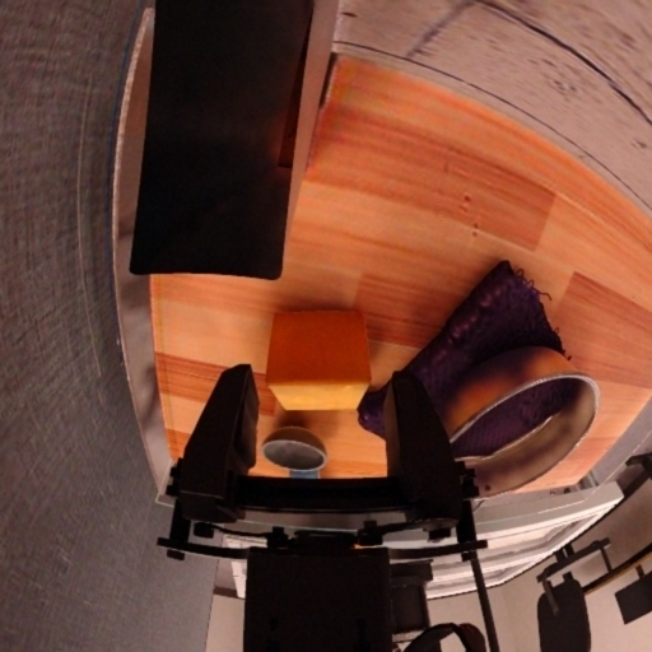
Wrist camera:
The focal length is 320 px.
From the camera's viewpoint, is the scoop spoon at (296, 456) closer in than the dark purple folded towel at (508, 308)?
no
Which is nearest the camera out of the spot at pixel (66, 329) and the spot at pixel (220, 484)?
the spot at pixel (220, 484)
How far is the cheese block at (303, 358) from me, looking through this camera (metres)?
0.116 m
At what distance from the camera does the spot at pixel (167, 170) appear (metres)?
0.016 m
